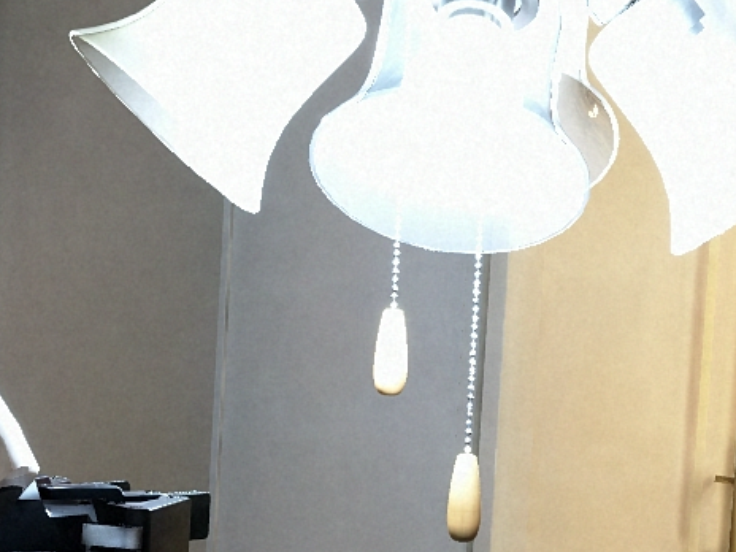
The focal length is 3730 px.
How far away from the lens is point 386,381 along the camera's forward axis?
1.825 m

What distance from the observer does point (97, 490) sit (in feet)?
5.403

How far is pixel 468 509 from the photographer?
1.786 m

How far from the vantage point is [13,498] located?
1.530 meters

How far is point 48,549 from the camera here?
1605 millimetres

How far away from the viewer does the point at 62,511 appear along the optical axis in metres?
1.612

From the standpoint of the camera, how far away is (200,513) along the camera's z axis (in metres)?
1.704

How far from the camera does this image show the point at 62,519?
160.8 cm
